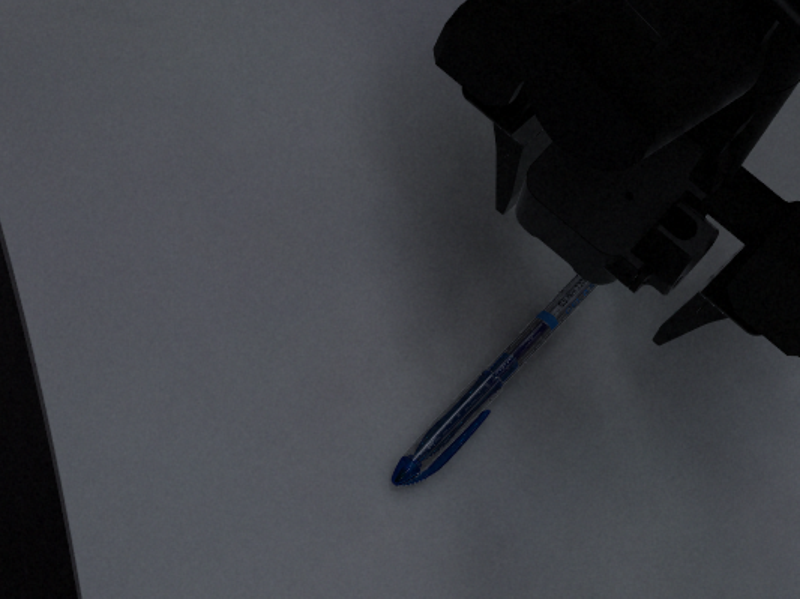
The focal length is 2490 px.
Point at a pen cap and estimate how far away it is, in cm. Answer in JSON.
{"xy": [472, 398], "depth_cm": 102.9}
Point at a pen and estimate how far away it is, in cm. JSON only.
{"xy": [550, 316], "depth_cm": 105.0}
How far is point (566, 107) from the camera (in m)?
0.836
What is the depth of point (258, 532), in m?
1.007
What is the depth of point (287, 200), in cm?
106.8
